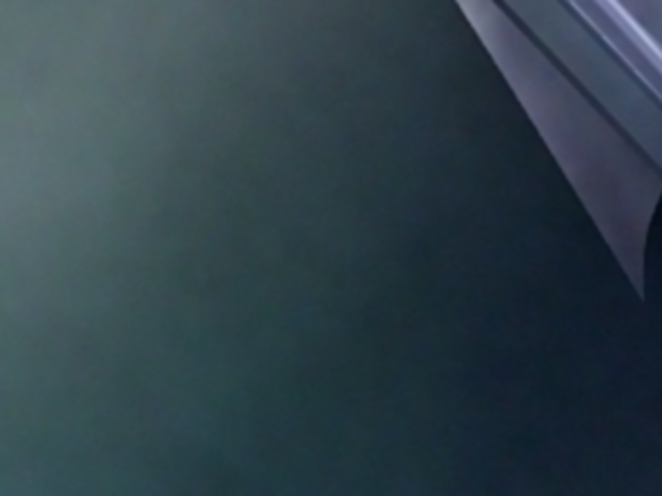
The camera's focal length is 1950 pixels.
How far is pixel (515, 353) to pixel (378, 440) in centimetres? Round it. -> 2
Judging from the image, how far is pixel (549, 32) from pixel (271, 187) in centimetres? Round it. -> 8
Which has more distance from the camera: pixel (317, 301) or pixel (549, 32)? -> pixel (317, 301)
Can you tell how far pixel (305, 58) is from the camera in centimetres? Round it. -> 25
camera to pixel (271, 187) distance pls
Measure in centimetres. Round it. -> 25
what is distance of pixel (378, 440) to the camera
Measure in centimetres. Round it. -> 26
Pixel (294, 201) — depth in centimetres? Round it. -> 25
